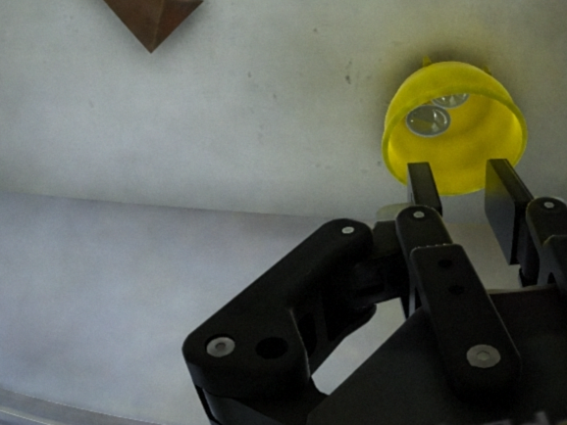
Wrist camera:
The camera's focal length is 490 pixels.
Operator: in the picture how much farther away the spot at (142, 212) is than the spot at (436, 62)
A. 20cm
B. 10cm
Robot: B.
Operator: How far is the spot at (404, 136) from me, looking through this camera?
A. 21cm
B. 14cm
Robot: A.
Operator: Give me the depth of the spot at (181, 101).
A. 22cm
B. 91cm
C. 36cm
D. 57cm
Robot: A.
Operator: Estimate depth: the spot at (168, 413).
A. 21cm
B. 11cm
C. 75cm
D. 40cm
Robot: A.
Operator: Please report the distance between the lens and the spot at (33, 150).
A. 52cm
B. 7cm
C. 26cm
D. 13cm
Robot: C.
Operator: How far is it from the spot at (352, 53) over to the spot at (142, 212)?
A. 32cm
B. 126cm
C. 63cm
D. 16cm
Robot: D.
Operator: Is the spot at (352, 53) in excess of 40cm from the lens?
A. Yes
B. No
Robot: B.
